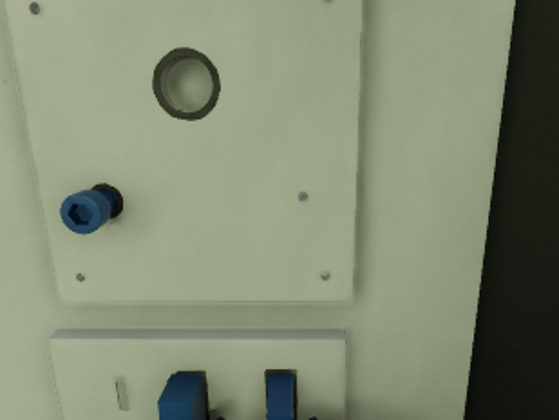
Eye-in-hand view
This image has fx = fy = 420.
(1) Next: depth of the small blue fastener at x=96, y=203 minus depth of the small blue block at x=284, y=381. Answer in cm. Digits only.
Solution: -3.0
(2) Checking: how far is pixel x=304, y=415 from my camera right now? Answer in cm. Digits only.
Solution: 16.5
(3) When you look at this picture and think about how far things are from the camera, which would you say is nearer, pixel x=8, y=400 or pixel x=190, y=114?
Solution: pixel x=190, y=114
